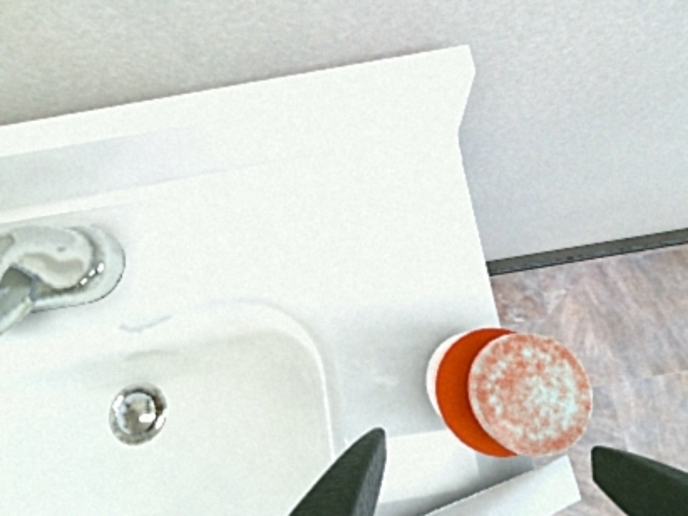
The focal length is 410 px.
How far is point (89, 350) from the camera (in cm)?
34.7
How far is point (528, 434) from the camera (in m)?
0.171
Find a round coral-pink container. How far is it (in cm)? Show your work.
Location: (548, 389)
Opposite edges: (469, 395), (592, 395)
Apparent size = 592 - 469 = 123 px
Actual size ~ 5.1 cm
Distance from the camera = focal length * actual size / apparent size = 410 * 5.1 / 123 = 17.0 cm
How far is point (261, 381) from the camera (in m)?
0.386
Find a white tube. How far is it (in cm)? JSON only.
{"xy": [491, 515], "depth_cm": 21.2}
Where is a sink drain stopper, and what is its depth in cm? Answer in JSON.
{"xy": [141, 404], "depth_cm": 38.6}
